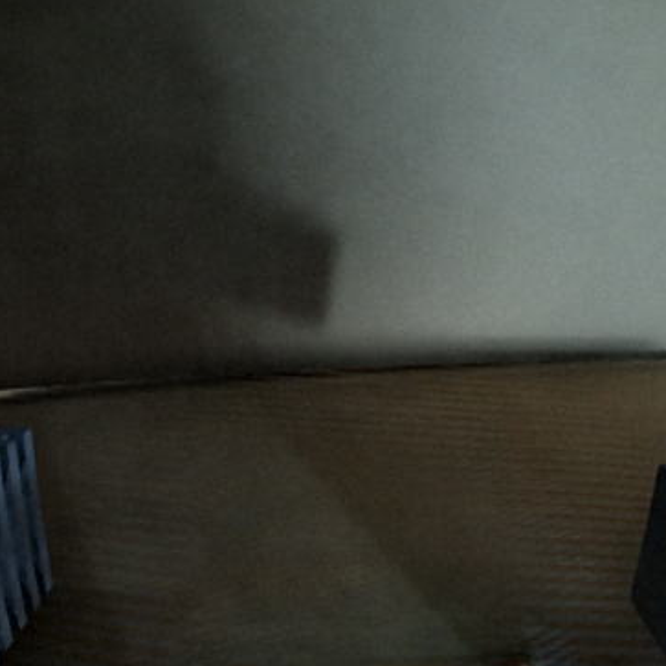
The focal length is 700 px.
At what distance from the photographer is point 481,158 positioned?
13.3cm

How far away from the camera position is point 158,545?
92mm

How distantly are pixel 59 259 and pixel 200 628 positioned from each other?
0.081 metres

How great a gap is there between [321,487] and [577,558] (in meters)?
0.040

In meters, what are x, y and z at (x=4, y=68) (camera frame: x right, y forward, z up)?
(-0.060, 0.114, 0.050)

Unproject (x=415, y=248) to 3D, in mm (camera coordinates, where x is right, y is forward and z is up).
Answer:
(16, 139, 17)

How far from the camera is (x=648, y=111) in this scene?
13.3cm

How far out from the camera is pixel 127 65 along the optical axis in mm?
117

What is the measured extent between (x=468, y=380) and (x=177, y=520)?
7.0 cm

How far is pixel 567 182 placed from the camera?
137 millimetres

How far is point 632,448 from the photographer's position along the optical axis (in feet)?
0.387

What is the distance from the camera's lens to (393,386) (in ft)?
0.455

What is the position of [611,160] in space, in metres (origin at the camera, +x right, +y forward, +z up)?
(0.057, 0.136, 0.038)

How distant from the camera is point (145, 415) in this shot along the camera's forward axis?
0.127 m

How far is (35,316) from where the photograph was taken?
13.3cm

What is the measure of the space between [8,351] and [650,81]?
14.4 centimetres

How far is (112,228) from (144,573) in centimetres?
6.9
